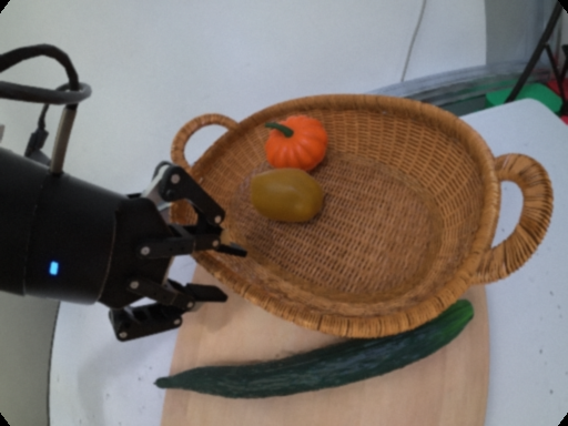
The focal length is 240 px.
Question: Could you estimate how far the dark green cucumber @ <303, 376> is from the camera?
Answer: 0.161 meters

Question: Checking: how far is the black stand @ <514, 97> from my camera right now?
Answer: 0.296 meters

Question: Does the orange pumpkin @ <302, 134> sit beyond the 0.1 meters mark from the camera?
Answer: yes

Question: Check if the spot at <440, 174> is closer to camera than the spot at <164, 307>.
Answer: no

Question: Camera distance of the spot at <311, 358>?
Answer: 0.169 meters

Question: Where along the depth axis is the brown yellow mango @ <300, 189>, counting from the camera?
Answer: 0.246 meters

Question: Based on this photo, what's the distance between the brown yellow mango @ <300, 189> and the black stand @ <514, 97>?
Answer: 0.527 meters

